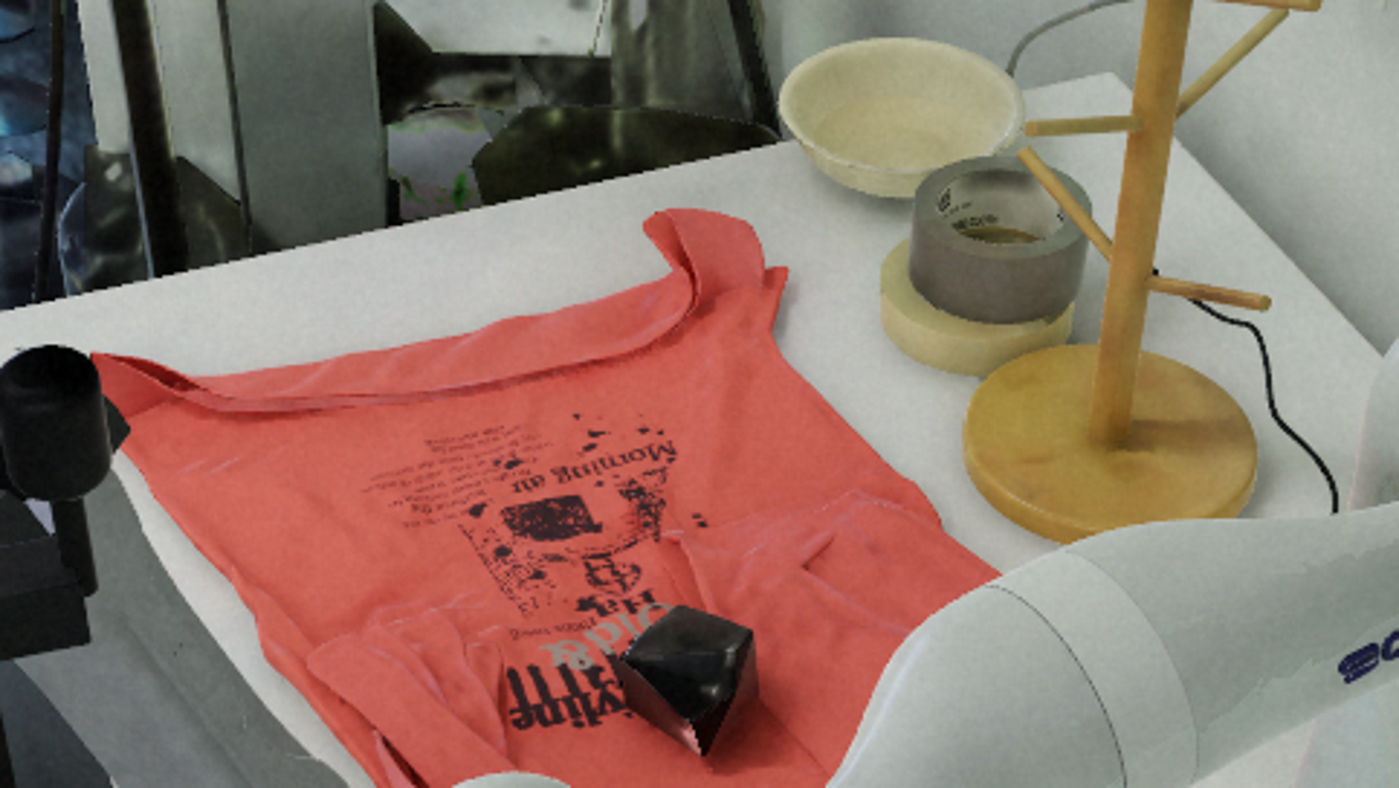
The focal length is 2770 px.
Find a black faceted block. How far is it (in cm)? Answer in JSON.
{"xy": [679, 656], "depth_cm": 135.0}
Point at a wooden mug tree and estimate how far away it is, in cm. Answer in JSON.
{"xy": [1099, 459], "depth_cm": 151.7}
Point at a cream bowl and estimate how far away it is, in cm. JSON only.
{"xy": [861, 91], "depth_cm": 180.6}
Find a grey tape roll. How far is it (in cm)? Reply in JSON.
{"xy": [1029, 282], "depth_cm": 157.5}
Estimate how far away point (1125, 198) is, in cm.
142.6
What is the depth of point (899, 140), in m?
1.79
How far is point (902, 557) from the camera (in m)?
1.46
